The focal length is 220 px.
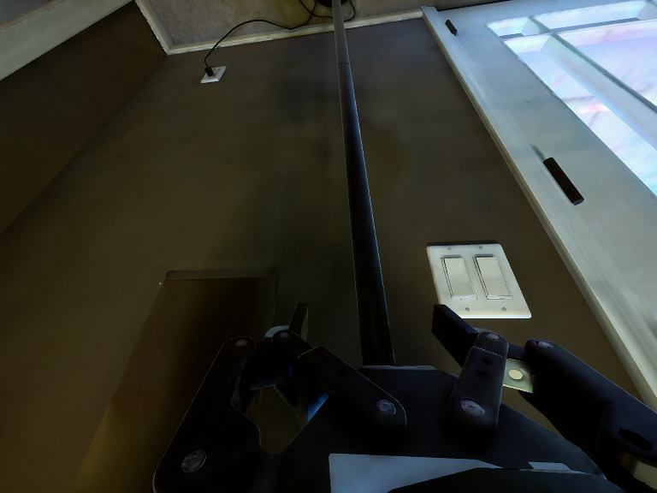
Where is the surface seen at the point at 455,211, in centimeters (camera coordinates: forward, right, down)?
(39.5, 22.4, -6.1)

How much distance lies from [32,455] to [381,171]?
66.7cm

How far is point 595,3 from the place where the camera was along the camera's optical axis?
2.487 feet

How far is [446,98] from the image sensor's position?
0.578m

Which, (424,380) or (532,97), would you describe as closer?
(424,380)

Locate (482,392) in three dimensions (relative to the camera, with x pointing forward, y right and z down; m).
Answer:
(0.070, 0.048, 0.045)

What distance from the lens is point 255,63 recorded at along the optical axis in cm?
84.2

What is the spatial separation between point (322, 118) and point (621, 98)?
69.8 cm

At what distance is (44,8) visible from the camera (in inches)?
23.80

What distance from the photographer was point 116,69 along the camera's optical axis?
784mm

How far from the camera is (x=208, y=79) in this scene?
0.805m

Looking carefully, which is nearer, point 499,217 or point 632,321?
point 632,321

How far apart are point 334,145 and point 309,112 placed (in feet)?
0.562

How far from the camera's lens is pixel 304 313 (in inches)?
5.18

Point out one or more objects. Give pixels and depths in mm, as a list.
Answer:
- black floor lamp [369,272]: 162 mm

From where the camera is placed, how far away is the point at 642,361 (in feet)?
0.808

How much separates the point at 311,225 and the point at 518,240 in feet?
1.112

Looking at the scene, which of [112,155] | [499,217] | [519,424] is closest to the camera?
[519,424]
